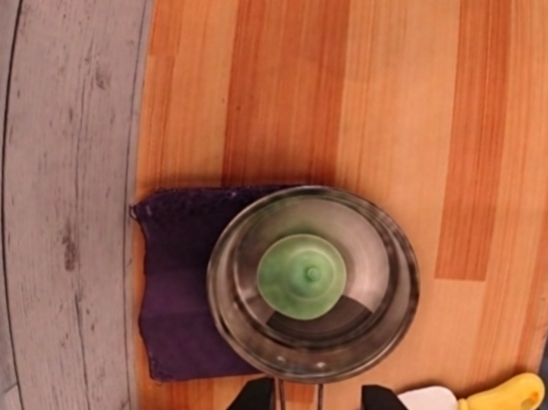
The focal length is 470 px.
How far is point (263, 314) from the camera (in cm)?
23.9
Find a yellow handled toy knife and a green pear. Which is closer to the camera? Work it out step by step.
Yellow handled toy knife: at (426, 406), depth ≈ 25.1 cm
Green pear: at (303, 271), depth ≈ 18.6 cm
Depths: 18.6 < 25.1
Closer: green pear
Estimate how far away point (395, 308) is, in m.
0.228
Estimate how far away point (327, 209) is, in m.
0.230
